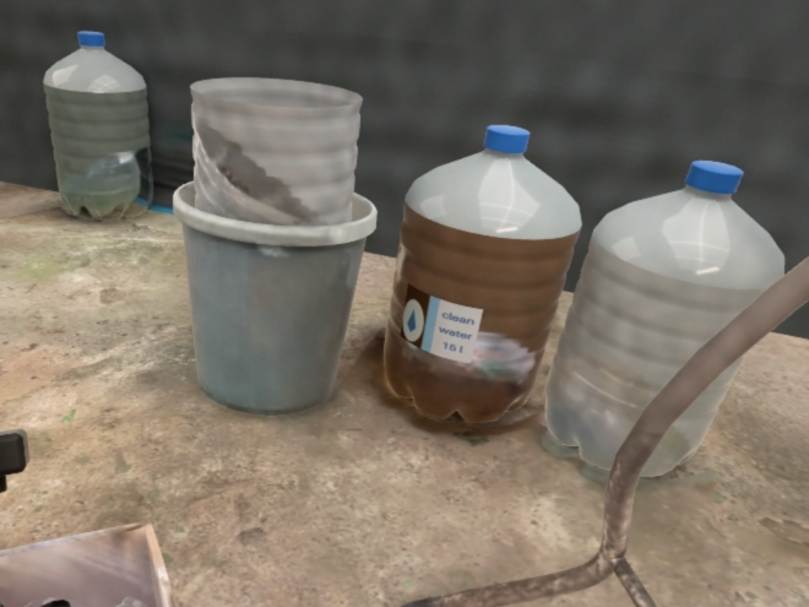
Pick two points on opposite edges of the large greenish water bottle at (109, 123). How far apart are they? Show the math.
Physical size ≈ 23.7 cm
Endpoints: (51, 132), (148, 118)
Apparent size = √((148 - 51)² + (132 - 118)²) = 98 px
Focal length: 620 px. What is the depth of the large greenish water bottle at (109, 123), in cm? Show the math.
Distance from the camera = focal length · physical size / apparent size = 620 · 23.7 / 98 = 149.9 cm
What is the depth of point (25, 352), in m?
1.105
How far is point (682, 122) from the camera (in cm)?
127.4
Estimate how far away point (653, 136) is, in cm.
130.2
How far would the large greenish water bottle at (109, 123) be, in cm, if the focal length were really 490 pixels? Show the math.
Distance from the camera = focal length · physical size / apparent size = 490 · 23.7 / 98 = 118.5 cm
